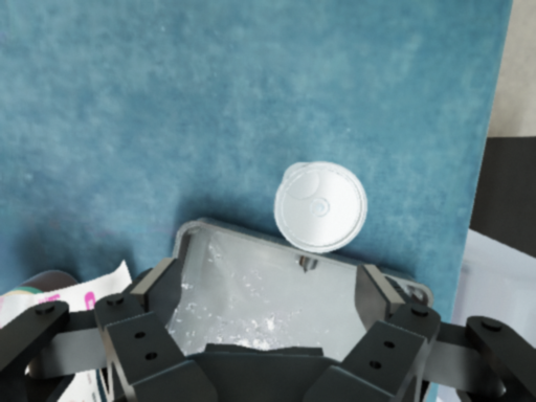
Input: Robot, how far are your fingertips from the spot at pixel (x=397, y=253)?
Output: 255 millimeters.
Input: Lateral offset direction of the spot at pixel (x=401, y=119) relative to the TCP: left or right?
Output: Right.
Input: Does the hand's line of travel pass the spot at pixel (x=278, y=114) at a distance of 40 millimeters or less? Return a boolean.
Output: False
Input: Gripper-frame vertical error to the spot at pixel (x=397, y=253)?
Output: Down: 63 millimeters.
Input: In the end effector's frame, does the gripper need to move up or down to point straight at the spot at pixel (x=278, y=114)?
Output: Up.
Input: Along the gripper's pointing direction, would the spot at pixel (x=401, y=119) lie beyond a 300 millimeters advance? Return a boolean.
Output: False
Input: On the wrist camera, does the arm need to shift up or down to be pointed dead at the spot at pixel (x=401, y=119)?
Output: Up.
